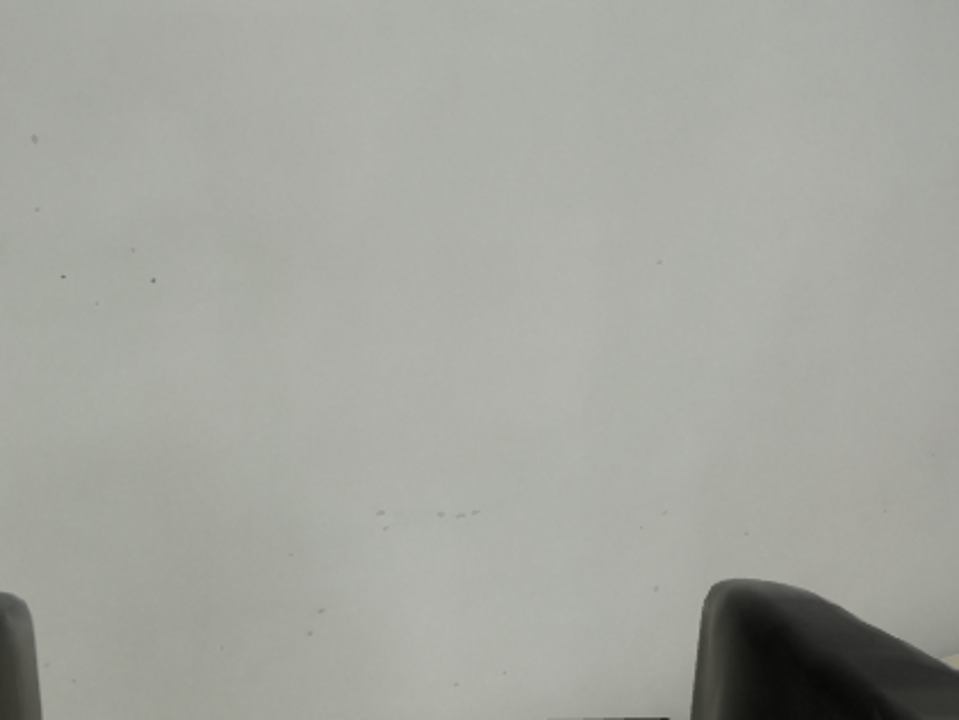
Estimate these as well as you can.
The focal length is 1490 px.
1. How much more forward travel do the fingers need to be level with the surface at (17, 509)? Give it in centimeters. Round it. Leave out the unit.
40
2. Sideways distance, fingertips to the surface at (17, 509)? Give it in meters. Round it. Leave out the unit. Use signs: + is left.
+0.13
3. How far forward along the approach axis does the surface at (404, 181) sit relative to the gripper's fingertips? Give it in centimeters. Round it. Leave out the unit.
44
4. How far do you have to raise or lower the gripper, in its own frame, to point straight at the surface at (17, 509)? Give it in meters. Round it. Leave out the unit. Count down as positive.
+0.12
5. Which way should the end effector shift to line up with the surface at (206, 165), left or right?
left
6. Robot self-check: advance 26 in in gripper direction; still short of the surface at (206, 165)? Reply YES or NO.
NO
